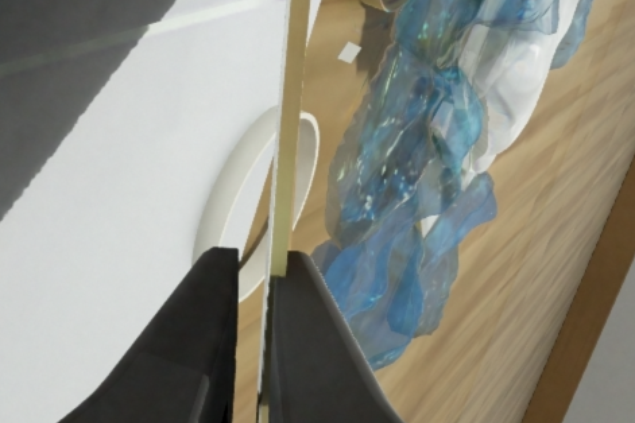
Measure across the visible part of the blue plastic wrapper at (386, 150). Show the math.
True size ~ 9.7 cm
Opposite edges: (338, 247), (429, 67)
Size in pixels = sqrt((429 - 338)**2 + (247 - 67)**2) = 202 px
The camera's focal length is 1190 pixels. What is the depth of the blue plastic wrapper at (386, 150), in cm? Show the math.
Depth = focal length * true size / size in pixels = 1190 * 9.7 / 202 = 57.1 cm
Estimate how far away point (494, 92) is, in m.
0.631
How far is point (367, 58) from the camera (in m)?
0.536
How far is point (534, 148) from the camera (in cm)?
111.8
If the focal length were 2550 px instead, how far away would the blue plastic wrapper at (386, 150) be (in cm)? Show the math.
Depth = focal length * true size / size in pixels = 2550 * 9.7 / 202 = 122.5 cm
